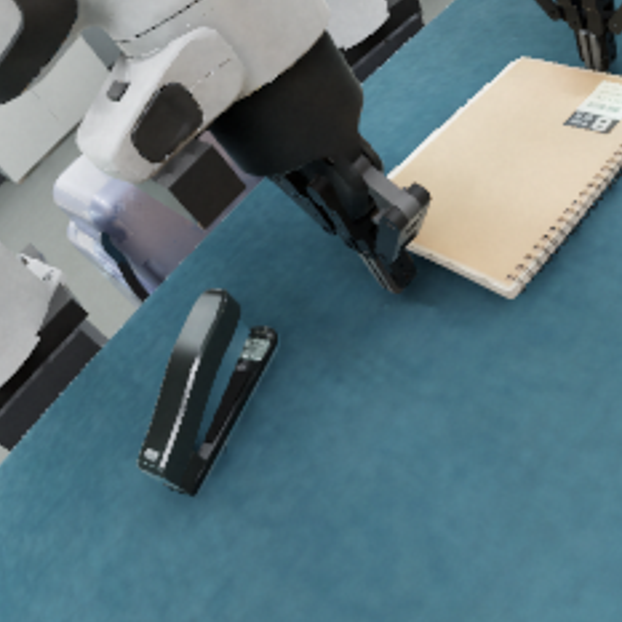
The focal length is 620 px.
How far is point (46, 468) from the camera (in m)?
0.460
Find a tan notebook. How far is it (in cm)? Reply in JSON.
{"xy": [569, 150], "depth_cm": 36.0}
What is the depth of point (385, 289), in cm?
38.7
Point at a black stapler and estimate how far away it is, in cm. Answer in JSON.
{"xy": [220, 391], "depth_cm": 38.0}
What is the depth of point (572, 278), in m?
0.316
